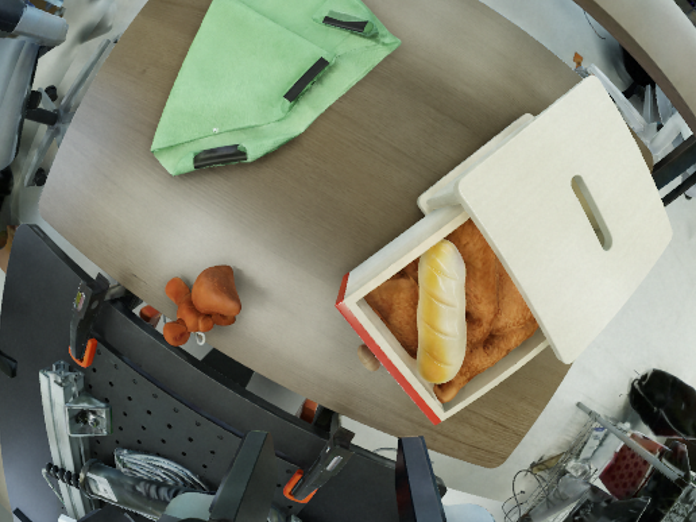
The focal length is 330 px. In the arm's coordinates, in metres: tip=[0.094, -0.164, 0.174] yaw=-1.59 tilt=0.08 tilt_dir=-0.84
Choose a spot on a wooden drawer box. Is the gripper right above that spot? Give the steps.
Wooden drawer box: pixel (564, 219)
Spot straight below the gripper: (336, 310)
Gap right in the image ≈ 0.141 m
Gap up in the image ≈ 0.078 m
Image right, in the arm's axes = (cos(yaw), sin(yaw)) = (cos(-1.59), sin(-1.59)) = (-0.019, -1.000)
Image up, in the arm's axes = (-sin(yaw), cos(yaw)) = (1.000, -0.019)
Move = gap right · image right + gap up · image up = 0.141 · (-0.019, -1.000) + 0.078 · (1.000, -0.019) = (0.075, -0.142) m
New position = tip + move = (0.094, -0.164) + (0.075, -0.142) = (0.169, -0.306) m
Distance to move = √(0.075² + (-0.142)²) = 0.161 m
Lined up (within 0.02 m)? 0.161 ≥ 0.02, so no
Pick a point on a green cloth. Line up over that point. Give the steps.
Green cloth: pixel (250, 104)
Spot straight below the gripper: (336, 310)
Gap right in the image ≈ -0.073 m
Gap up in the image ≈ 0.180 m
Image right, in the arm's axes = (cos(yaw), sin(yaw)) = (cos(-1.59), sin(-1.59)) = (-0.019, -1.000)
Image up, in the arm's axes = (-sin(yaw), cos(yaw)) = (1.000, -0.019)
Move = gap right · image right + gap up · image up = -0.073 · (-0.019, -1.000) + 0.180 · (1.000, -0.019) = (0.181, 0.070) m
New position = tip + move = (0.094, -0.164) + (0.181, 0.070) = (0.275, -0.094) m
Distance to move = √(0.181² + 0.070²) = 0.194 m
Already lined up (within 0.02 m)? 0.194 ≥ 0.02, so no
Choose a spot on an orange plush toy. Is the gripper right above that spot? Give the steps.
Orange plush toy: pixel (221, 309)
Spot straight below the gripper: (336, 310)
Gap right in the image ≈ -0.087 m
Gap up in the image ≈ 0.010 m
Image right, in the arm's axes = (cos(yaw), sin(yaw)) = (cos(-1.59), sin(-1.59)) = (-0.019, -1.000)
Image up, in the arm's axes = (-sin(yaw), cos(yaw)) = (1.000, -0.019)
Move = gap right · image right + gap up · image up = -0.087 · (-0.019, -1.000) + 0.010 · (1.000, -0.019) = (0.012, 0.087) m
New position = tip + move = (0.094, -0.164) + (0.012, 0.087) = (0.106, -0.077) m
Distance to move = √(0.012² + 0.087²) = 0.088 m
Lined up (within 0.02 m)? 0.088 ≥ 0.02, so no
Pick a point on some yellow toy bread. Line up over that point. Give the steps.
Yellow toy bread: pixel (440, 290)
Spot straight below the gripper: (336, 310)
Gap right in the image ≈ 0.062 m
Gap up in the image ≈ 0.033 m
Image right, in the arm's axes = (cos(yaw), sin(yaw)) = (cos(-1.59), sin(-1.59)) = (-0.019, -1.000)
Image up, in the arm's axes = (-sin(yaw), cos(yaw)) = (1.000, -0.019)
Move = gap right · image right + gap up · image up = 0.062 · (-0.019, -1.000) + 0.033 · (1.000, -0.019) = (0.032, -0.063) m
New position = tip + move = (0.094, -0.164) + (0.032, -0.063) = (0.126, -0.227) m
Distance to move = √(0.032² + (-0.063)²) = 0.071 m
Already lined up (within 0.02 m)? 0.071 ≥ 0.02, so no
